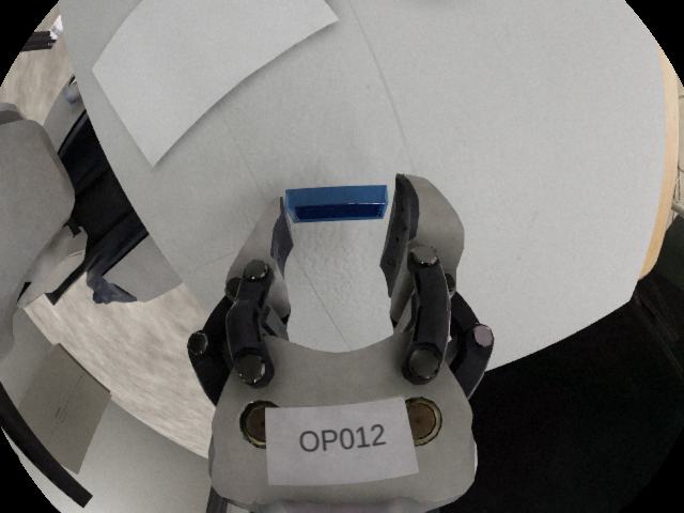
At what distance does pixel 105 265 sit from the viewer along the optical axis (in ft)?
1.558

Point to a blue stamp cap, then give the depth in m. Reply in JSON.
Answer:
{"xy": [336, 199], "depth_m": 0.120}

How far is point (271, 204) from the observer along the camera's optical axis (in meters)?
0.110

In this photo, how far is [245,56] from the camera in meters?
0.107

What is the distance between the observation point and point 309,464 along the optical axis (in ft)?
0.161

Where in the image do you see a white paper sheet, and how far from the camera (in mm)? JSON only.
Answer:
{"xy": [146, 83], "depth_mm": 108}

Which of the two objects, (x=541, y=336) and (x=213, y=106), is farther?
(x=541, y=336)

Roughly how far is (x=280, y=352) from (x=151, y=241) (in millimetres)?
525

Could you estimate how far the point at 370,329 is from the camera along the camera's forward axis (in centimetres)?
21.9

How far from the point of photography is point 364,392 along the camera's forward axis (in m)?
0.060

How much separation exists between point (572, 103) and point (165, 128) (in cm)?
27.1

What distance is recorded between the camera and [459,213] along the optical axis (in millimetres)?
159

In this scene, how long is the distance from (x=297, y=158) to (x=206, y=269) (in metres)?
0.114

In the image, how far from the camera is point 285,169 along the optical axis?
0.147 metres

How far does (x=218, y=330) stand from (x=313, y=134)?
0.365 ft

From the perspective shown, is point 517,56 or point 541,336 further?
point 541,336

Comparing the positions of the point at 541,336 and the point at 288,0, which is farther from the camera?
the point at 541,336

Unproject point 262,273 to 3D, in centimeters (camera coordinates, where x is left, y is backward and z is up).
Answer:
(2.5, -8.0, -0.5)

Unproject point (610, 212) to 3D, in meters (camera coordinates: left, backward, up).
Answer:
(-0.246, -0.148, 0.041)
